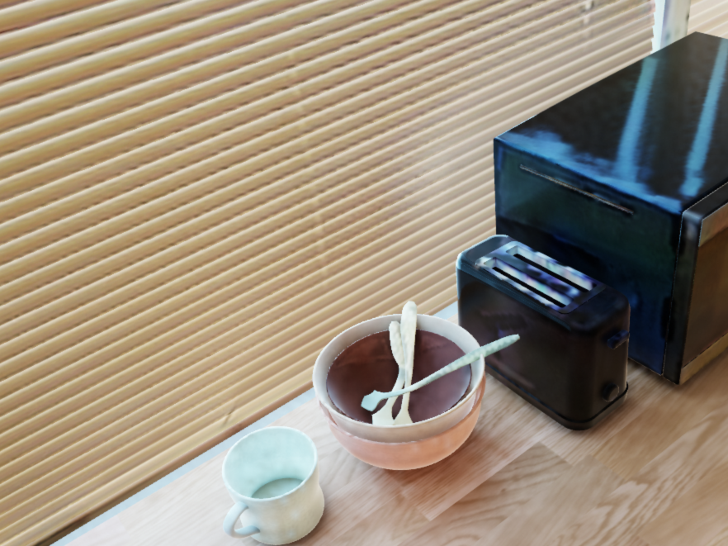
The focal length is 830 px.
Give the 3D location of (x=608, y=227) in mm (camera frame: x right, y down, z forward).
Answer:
(280, -52, 955)

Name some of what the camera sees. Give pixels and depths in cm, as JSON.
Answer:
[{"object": "white mug", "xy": [275, 467], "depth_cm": 93.7}, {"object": "light blue utensil", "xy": [371, 402], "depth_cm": 96.2}, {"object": "cream-white spoon", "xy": [406, 329], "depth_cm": 98.9}, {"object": "black toaster", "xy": [494, 286], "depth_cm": 96.2}, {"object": "pink bowl", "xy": [397, 453], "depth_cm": 87.1}]

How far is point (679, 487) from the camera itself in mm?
884

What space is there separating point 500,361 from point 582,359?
136mm

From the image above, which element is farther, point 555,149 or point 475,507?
point 555,149

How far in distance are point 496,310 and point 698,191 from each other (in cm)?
25.5

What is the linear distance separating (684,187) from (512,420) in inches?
12.89

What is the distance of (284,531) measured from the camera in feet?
2.85

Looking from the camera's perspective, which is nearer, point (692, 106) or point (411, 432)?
point (411, 432)

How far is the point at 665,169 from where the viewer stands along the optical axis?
3.052 feet

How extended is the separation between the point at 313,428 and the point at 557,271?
13.72 inches

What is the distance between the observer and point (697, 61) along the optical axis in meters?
1.14

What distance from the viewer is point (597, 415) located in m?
0.95

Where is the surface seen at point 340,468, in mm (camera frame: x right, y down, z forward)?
(-27, 226, 959)

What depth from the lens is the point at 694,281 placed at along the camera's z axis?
0.89 metres

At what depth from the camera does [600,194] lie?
942 mm

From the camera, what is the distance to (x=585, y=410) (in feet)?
3.08

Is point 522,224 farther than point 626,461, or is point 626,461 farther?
point 522,224
